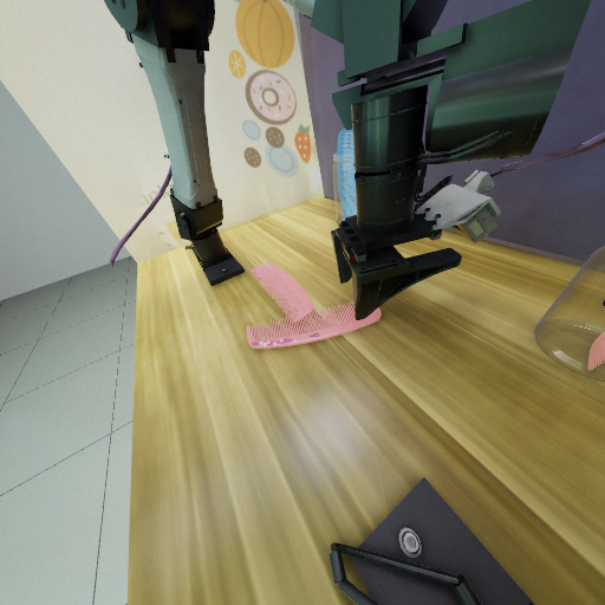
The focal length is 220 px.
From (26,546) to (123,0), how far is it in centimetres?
148.4

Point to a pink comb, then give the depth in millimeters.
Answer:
[288, 339], 295 millimeters

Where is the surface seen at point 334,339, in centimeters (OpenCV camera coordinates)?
(4.4, 5.0, 29.0)

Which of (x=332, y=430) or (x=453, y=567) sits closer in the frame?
(x=453, y=567)

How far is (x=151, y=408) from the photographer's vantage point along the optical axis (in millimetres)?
255

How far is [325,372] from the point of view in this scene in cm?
25.5

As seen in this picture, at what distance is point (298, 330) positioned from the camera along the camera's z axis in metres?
0.305

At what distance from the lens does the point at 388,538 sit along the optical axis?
143mm

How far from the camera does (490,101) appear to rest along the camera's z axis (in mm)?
129

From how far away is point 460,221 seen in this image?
21.0 cm

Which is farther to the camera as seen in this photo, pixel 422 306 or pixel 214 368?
pixel 422 306

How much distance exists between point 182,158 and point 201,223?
109mm

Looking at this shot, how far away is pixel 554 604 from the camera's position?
0.405 feet

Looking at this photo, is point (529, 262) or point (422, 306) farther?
point (529, 262)

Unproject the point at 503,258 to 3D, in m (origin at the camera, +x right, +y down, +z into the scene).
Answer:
(0.340, -0.075, 0.364)

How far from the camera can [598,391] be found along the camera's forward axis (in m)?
0.199

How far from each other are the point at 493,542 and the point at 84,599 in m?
1.165

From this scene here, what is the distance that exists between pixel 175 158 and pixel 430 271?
39.8 centimetres
